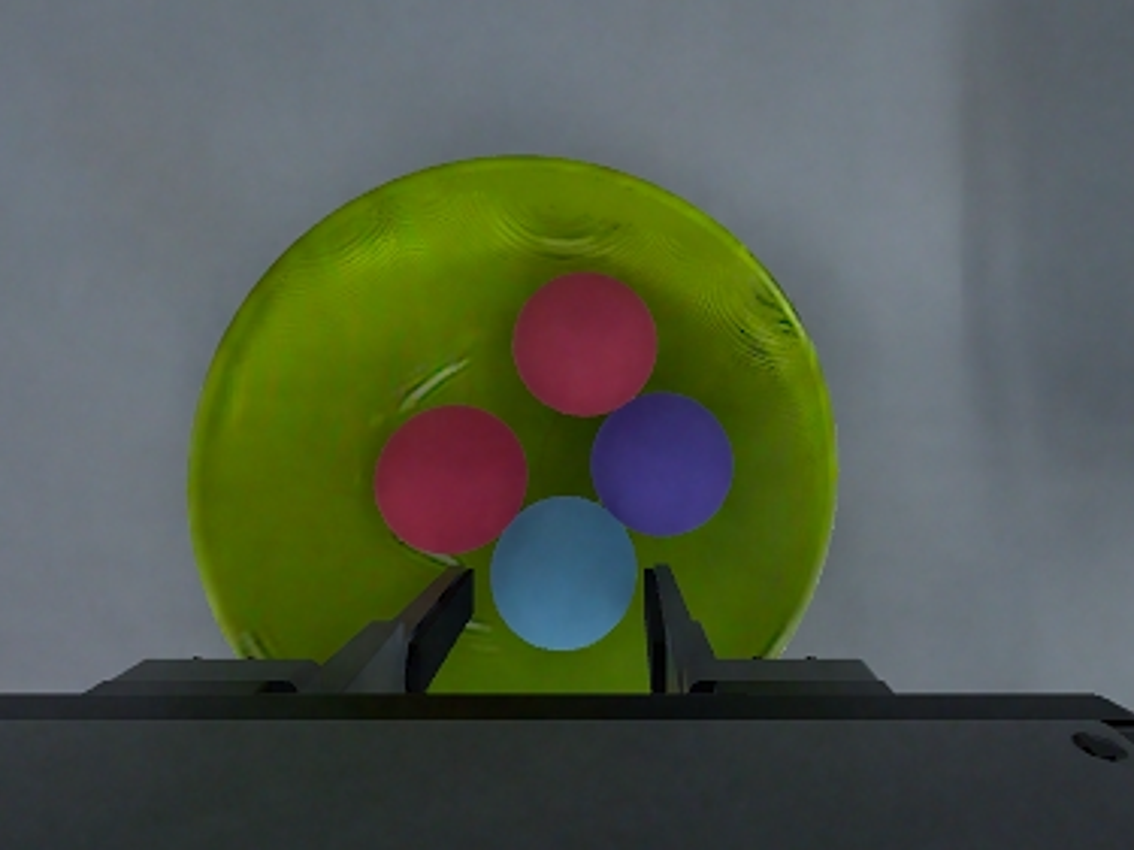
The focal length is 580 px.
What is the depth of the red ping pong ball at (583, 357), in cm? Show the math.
Physical span ~ 3.7 cm
Endpoints: (583, 272), (583, 417)
Span in the image = 417 - 272 = 145 px
Depth = focal length * physical span / span in the image = 580 * 3.7 / 145 = 14.8 cm
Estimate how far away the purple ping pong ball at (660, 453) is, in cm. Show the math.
Physical span ~ 3.6 cm
Endpoints: (660, 393), (660, 534)
Span in the image = 534 - 393 = 141 px
Depth = focal length * physical span / span in the image = 580 * 3.6 / 141 = 14.8 cm
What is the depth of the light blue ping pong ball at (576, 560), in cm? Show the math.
Physical span ~ 3.6 cm
Endpoints: (511, 626), (616, 520)
Span in the image = sqrt((616 - 511)**2 + (626 - 520)**2) = 149 px
Depth = focal length * physical span / span in the image = 580 * 3.6 / 149 = 14.0 cm
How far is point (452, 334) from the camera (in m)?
0.173
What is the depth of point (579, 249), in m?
0.164
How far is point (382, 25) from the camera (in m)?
0.178
